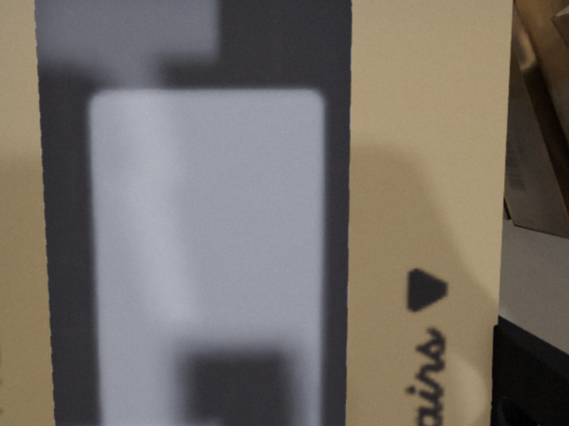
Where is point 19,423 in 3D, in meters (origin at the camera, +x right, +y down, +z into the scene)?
(-0.041, 0.033, 0.096)

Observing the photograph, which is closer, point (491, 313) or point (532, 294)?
point (491, 313)

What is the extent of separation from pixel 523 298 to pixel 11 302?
0.21 meters

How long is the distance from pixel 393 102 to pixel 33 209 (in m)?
0.06

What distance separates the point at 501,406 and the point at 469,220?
3.1 cm

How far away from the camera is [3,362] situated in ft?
0.31

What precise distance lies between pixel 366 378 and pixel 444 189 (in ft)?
0.11

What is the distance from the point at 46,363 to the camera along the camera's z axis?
95 mm

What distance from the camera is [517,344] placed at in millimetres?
97

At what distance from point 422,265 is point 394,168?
0.02m

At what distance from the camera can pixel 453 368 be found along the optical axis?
0.10 meters

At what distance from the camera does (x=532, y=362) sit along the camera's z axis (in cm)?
9.3

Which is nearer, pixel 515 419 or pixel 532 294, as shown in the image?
pixel 515 419

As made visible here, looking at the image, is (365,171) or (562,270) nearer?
(365,171)

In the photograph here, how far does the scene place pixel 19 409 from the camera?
9.6 cm

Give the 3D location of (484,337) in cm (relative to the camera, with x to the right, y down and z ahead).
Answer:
(3.2, 2.0, 10.5)

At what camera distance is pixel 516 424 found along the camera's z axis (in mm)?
104

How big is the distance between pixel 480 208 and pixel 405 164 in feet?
0.05

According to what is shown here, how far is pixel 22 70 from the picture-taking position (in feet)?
0.29

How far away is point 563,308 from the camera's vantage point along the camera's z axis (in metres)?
0.26

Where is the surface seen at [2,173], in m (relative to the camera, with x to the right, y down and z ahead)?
(-0.042, -0.006, 0.090)
